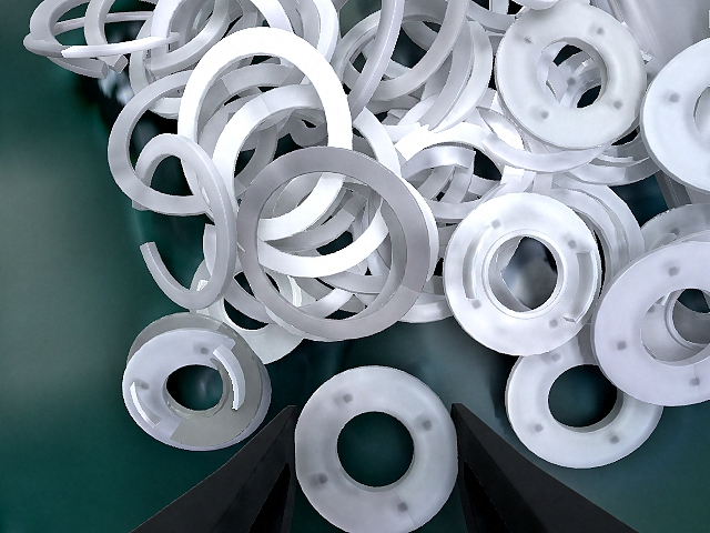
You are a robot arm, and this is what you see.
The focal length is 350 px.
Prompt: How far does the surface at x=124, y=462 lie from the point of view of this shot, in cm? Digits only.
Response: 12.3

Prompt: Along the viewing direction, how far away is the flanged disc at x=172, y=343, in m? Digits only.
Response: 0.106

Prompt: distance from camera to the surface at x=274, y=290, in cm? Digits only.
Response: 9.7

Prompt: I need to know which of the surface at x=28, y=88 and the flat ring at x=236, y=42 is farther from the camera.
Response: surface at x=28, y=88

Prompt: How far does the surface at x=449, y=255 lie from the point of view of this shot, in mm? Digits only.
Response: 96

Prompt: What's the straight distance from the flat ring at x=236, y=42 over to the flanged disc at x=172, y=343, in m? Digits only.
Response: 0.085

